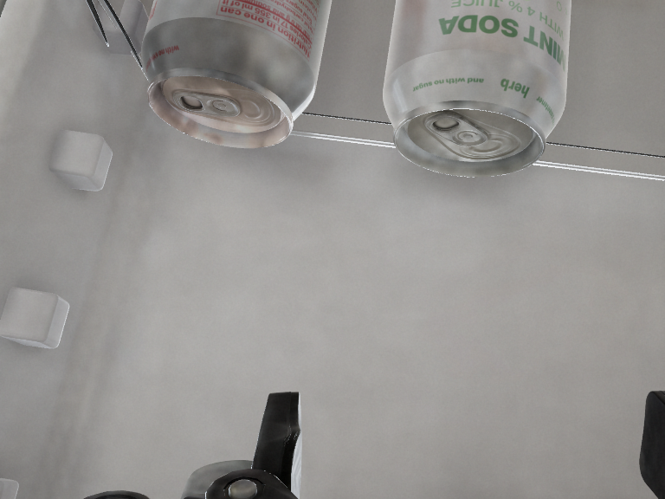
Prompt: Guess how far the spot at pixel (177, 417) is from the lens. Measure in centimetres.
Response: 27.6

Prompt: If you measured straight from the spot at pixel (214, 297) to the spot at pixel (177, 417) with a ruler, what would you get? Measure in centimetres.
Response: 5.2

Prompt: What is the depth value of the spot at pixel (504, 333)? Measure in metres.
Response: 0.284

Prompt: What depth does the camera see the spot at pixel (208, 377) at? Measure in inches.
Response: 11.1

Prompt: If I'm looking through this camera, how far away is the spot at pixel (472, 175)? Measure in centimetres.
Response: 27.0

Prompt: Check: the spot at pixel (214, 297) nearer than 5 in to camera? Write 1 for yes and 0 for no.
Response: 0

